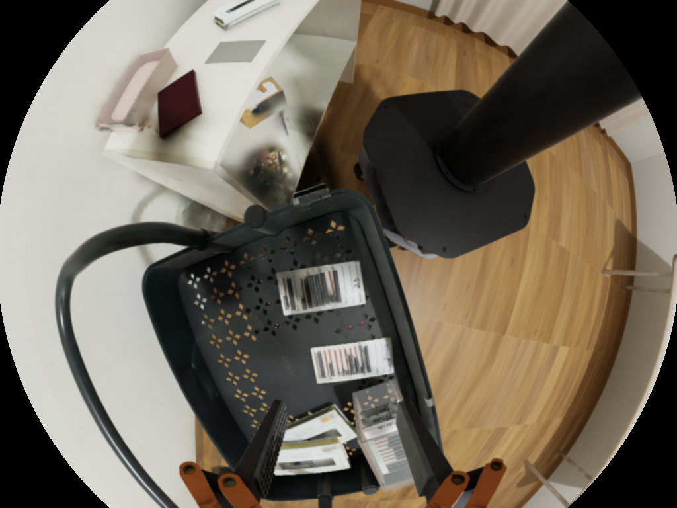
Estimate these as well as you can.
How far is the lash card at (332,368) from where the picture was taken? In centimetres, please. Around 26.7 cm
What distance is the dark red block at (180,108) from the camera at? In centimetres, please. Around 23.6 cm
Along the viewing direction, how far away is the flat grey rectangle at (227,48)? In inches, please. Around 9.7 in
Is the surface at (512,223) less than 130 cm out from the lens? Yes
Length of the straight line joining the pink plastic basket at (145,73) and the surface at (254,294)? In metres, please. Around 0.424 m
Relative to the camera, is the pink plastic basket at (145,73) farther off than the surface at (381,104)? No
